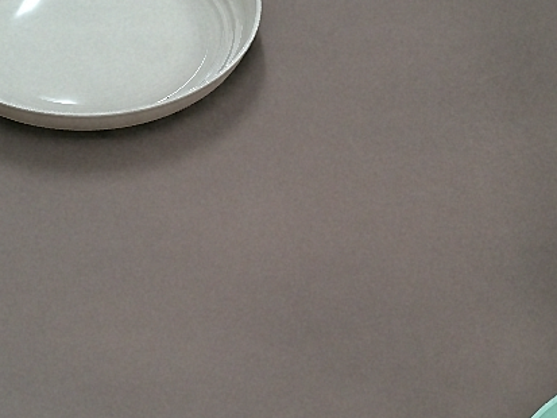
**Question:** I'd like the distance from the camera to the spot at (x=43, y=271). Use m.
**Answer:** 2.14m.

**Question:** I'd like the distance from the camera to the spot at (x=6, y=171). Use m.
**Answer:** 2.20m.

**Question:** I'd like the distance from the camera to the spot at (x=279, y=165). Use m.
**Answer:** 2.21m.

**Question:** I'd like the distance from the camera to the spot at (x=474, y=146). Use m.
**Answer:** 2.23m.

**Question:** I'd like the distance from the camera to the spot at (x=18, y=232). Use m.
**Answer:** 2.17m.

**Question:** I'd like the distance from the camera to the spot at (x=82, y=217). Use m.
**Answer:** 2.18m.

**Question:** Given 5m, is the spot at (x=370, y=194) nearer the camera than that? Answer yes or no.
**Answer:** Yes.

**Question:** The spot at (x=18, y=232) from the spot at (x=43, y=271), distance in m?
**Answer:** 0.03m.

